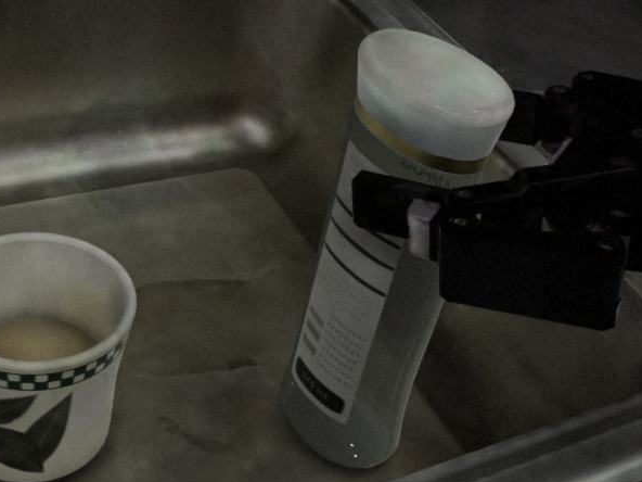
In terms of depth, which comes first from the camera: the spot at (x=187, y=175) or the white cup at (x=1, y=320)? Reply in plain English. Should be the white cup at (x=1, y=320).
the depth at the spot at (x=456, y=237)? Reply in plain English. About 331 mm from the camera.
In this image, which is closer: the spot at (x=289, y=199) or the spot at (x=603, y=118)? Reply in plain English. I'd say the spot at (x=603, y=118).
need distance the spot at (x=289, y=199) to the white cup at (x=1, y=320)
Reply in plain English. That's roughly 227 mm.
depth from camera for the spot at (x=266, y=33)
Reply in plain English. Roughly 663 mm from the viewpoint.
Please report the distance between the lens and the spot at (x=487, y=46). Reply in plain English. That's 612 mm.
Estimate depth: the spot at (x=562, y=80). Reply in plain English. 595 mm or so.
